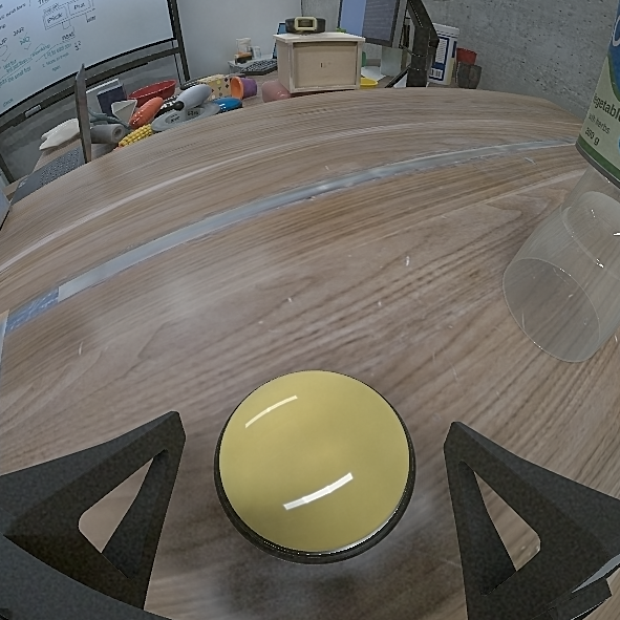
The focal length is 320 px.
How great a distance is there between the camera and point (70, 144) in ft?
2.080

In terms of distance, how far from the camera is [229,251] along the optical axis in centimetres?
21.2

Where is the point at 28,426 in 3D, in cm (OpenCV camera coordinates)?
(-17.8, 7.4, 13.4)

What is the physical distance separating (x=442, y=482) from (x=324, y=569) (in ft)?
0.217

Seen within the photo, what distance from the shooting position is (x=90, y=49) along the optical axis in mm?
953

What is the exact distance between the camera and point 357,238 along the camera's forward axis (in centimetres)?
21.6

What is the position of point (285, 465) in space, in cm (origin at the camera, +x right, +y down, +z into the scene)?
(-0.8, 5.2, 9.7)

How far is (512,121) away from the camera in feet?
1.353

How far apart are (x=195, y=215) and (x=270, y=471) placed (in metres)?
0.210

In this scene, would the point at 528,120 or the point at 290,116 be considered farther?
the point at 528,120

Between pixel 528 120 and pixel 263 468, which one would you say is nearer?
pixel 263 468

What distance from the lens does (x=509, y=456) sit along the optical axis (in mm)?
68

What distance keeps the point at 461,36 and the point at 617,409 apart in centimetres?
130.2

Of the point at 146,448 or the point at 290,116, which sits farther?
the point at 290,116

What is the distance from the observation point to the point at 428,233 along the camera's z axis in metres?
0.220

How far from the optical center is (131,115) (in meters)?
0.558

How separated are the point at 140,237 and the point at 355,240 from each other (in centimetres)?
17.1
